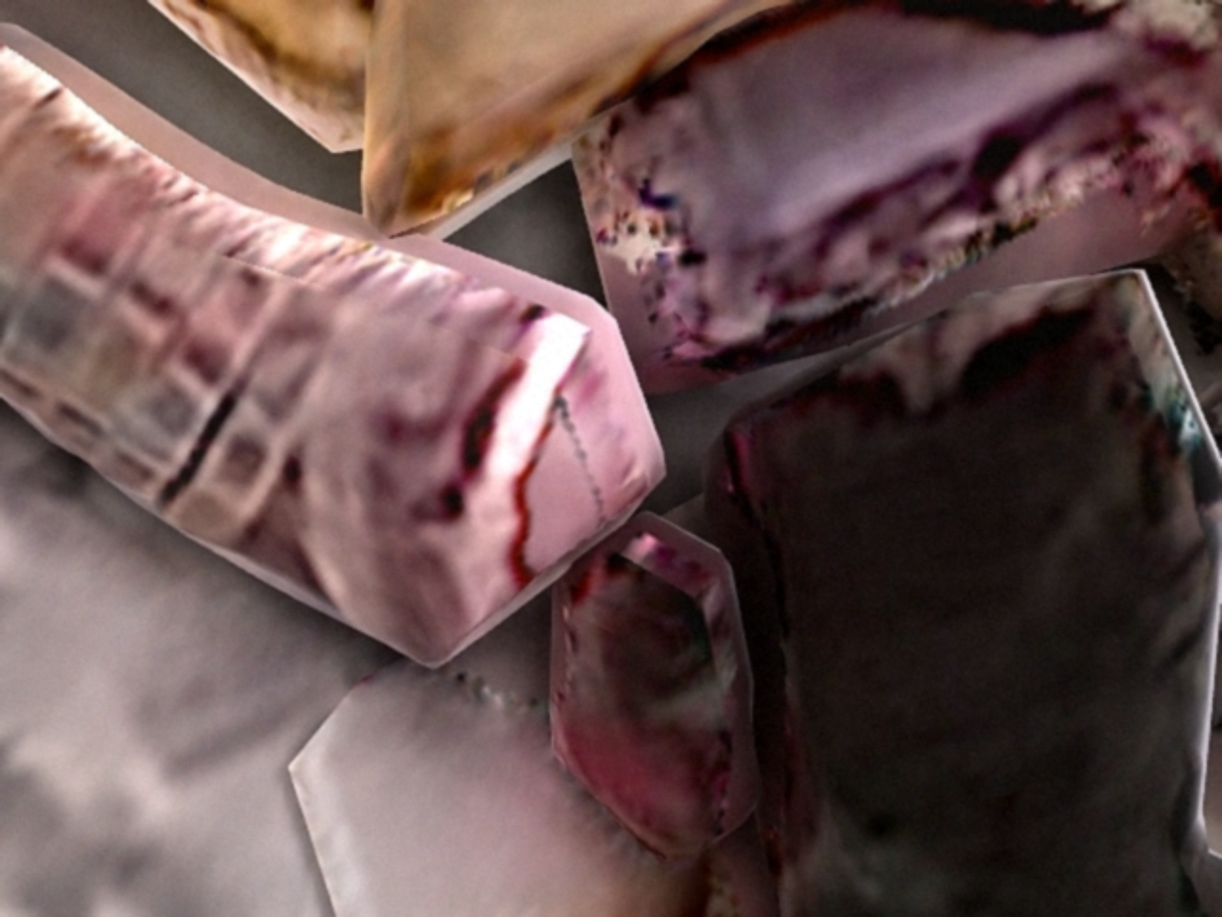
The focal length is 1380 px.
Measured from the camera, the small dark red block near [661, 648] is 8.1 inches away.
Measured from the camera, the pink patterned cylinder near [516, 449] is 7.9 inches away.
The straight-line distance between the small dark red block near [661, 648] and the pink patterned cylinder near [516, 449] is 1.5 inches.
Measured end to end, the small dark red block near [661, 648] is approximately 2.2 inches.
